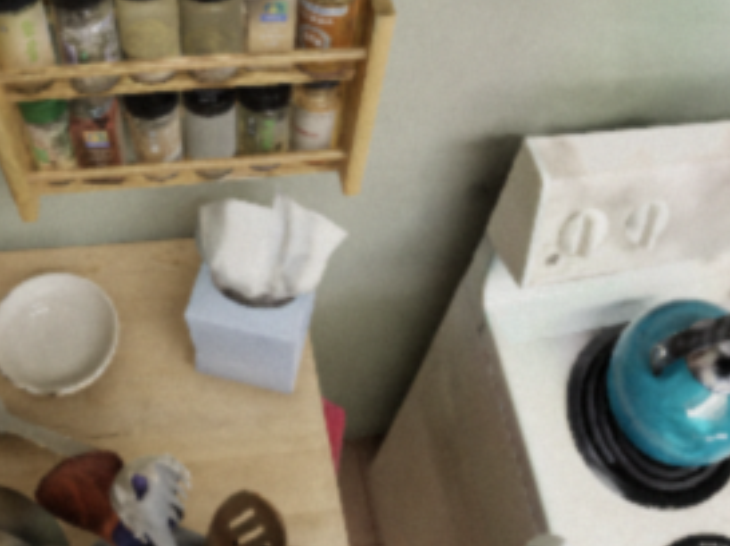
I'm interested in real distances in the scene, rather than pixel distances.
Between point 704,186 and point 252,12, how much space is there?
517 millimetres

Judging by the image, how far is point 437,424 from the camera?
1141 mm

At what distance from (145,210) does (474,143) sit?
0.388m

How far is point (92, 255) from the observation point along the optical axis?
2.848 feet

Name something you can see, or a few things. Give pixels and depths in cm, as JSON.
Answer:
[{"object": "white bowl", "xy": [33, 327], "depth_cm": 79.6}]

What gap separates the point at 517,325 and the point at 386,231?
0.707 feet

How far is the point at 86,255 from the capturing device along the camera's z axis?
0.867 metres

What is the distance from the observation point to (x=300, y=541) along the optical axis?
0.735 meters

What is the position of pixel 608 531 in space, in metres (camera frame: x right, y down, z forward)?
(0.263, 0.290, 0.775)

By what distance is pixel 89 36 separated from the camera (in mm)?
510

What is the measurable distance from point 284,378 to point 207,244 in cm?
16.5

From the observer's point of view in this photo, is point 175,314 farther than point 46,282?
Yes

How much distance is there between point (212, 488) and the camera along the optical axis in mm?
750

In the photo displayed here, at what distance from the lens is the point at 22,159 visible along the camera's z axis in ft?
2.006

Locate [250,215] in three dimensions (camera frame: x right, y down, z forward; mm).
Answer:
(-105, -52, 686)

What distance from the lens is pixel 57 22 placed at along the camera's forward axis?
0.500 m

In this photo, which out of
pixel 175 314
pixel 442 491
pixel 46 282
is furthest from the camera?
pixel 442 491

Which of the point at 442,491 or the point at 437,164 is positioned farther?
the point at 442,491
